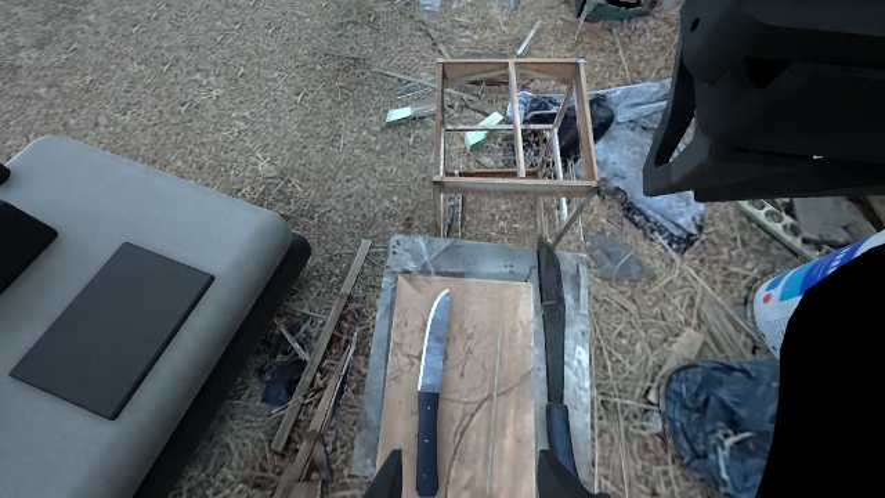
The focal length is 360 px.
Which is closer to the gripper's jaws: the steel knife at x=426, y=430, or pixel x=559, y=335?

the steel knife at x=426, y=430

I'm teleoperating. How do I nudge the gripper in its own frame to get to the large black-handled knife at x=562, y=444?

right 0.142 m, down 0.267 m and forward 0.271 m

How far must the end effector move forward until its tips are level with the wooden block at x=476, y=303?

0.364 m

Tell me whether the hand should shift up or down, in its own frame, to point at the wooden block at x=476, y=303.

down

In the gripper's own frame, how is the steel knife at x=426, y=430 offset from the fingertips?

left 0.028 m, down 0.236 m and forward 0.261 m

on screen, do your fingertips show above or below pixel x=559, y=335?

below

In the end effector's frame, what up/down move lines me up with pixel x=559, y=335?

down 0.167 m

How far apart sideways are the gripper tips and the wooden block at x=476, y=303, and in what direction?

right 0.038 m

